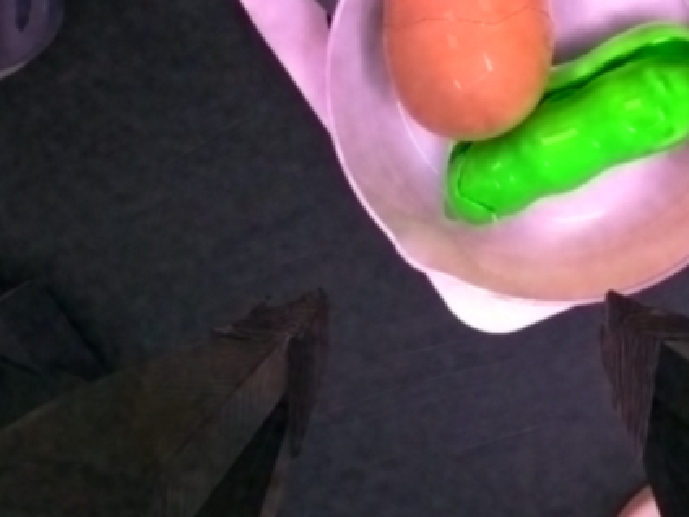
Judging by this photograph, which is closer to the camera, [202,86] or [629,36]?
[629,36]

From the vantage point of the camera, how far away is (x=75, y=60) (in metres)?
0.321

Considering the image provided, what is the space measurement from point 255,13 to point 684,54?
130 millimetres

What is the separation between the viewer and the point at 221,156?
316mm

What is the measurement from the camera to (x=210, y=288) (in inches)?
13.79

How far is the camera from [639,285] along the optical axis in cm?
20.0

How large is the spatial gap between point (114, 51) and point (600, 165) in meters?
0.204

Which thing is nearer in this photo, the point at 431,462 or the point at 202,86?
the point at 202,86

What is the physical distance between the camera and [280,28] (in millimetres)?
244

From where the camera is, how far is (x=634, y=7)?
20.0 cm

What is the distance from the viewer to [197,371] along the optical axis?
10.5cm

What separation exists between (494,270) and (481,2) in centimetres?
8.4

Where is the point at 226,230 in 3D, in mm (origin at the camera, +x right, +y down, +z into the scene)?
(-49, -13, 332)

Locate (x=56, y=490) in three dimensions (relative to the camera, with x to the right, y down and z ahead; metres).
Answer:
(-0.027, 0.022, 0.076)

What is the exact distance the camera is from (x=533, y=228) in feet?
0.772

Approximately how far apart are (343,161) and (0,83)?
0.194m

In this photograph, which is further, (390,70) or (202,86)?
(202,86)
